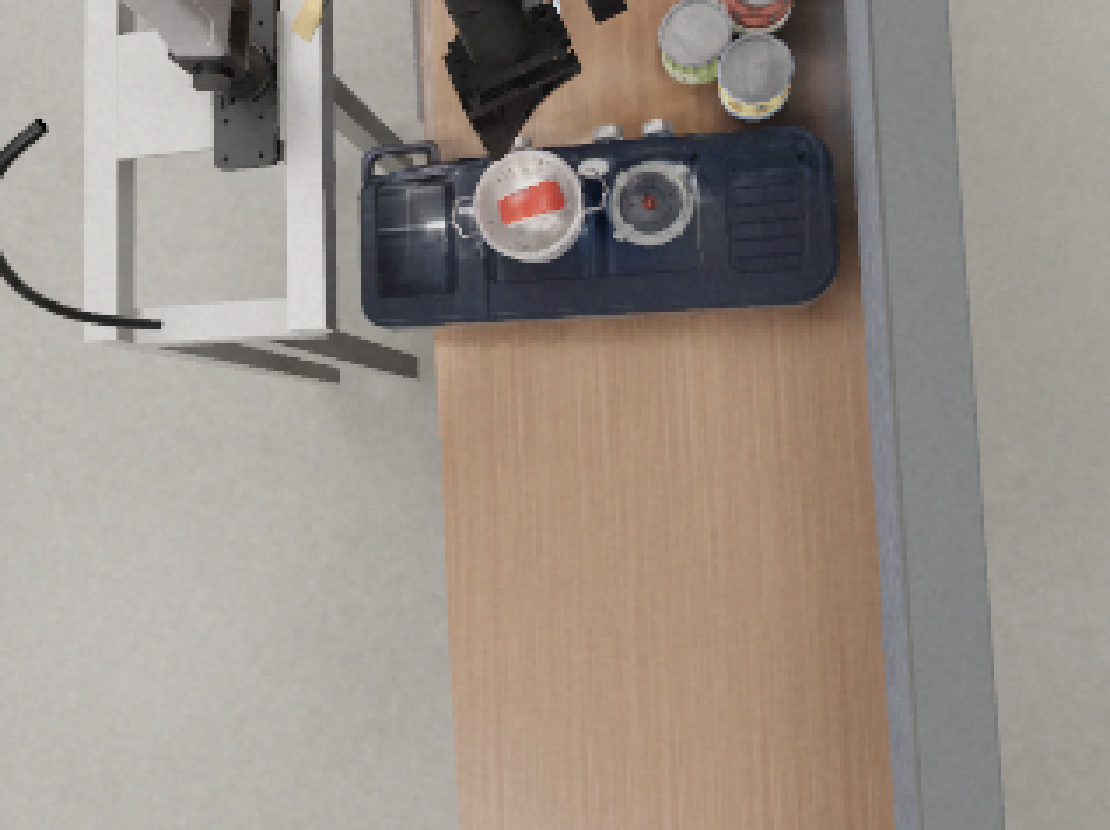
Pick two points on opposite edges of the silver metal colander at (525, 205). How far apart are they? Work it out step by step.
True span ≈ 9.8 cm
Edge pixels: (492, 244), (564, 161)
Span in pixels = √((564 - 492)² + (244 - 161)²) = 110 px
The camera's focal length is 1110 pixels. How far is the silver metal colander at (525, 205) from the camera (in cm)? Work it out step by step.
Distance = focal length × true span / span in pixels = 1110 × 9.8 / 110 = 98.9 cm
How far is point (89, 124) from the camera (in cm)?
122.8
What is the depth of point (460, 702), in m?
1.06
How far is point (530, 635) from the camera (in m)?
1.05
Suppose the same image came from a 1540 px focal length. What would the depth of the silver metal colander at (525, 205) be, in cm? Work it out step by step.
Distance = focal length × true span / span in pixels = 1540 × 9.8 / 110 = 137.2 cm
